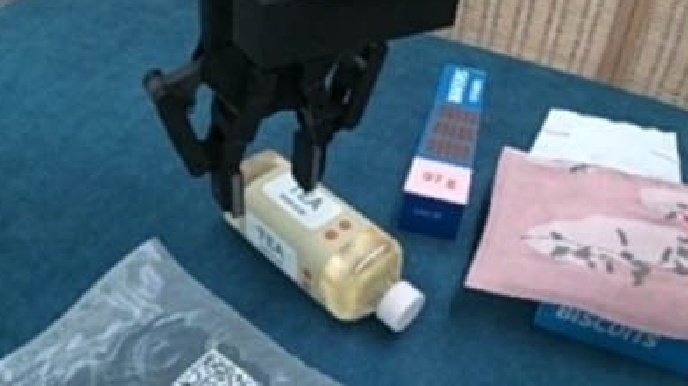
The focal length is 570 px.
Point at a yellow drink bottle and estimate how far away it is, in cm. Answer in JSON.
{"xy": [329, 241], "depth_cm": 40.7}
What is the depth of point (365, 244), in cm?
40.5
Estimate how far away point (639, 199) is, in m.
0.41
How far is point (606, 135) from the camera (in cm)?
57.6
